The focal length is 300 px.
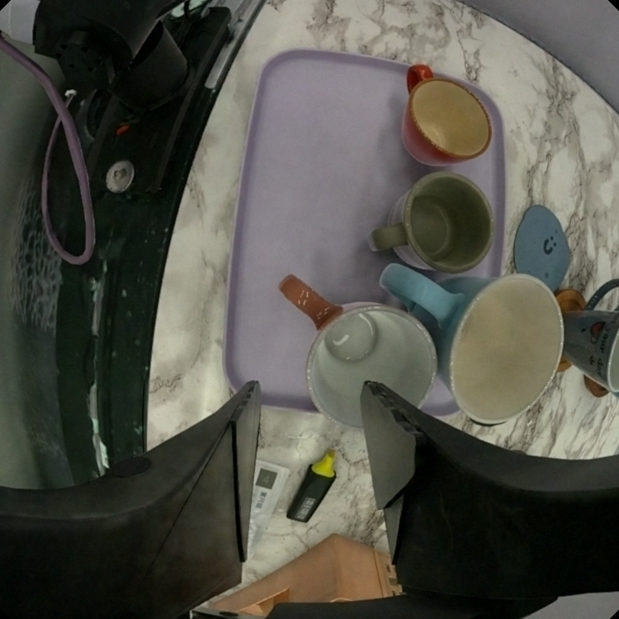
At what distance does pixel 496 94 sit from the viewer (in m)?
0.201

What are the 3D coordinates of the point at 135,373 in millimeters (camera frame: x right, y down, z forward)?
(-162, 60, 240)

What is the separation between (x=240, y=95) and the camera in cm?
20.4

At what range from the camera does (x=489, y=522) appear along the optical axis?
0.034m

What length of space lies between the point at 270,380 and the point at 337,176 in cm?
17.3

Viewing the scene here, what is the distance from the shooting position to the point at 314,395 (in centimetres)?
14.5

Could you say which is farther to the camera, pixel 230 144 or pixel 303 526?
pixel 303 526

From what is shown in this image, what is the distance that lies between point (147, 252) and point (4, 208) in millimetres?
252

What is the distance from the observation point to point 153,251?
224 millimetres

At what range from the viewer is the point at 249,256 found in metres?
0.223

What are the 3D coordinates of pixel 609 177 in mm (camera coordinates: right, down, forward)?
(381, -168, 210)

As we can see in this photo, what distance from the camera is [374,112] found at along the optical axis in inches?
8.09

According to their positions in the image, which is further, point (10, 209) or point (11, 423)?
point (11, 423)

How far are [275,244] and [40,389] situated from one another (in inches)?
13.06

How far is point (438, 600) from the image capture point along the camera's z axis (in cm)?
4.1

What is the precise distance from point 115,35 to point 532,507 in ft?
0.680

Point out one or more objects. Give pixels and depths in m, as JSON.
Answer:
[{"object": "blue coaster", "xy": [531, 247], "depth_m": 0.222}, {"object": "grey-green cup", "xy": [447, 224], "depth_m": 0.214}, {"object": "red cup", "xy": [430, 119], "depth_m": 0.196}]

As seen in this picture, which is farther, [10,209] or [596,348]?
[10,209]
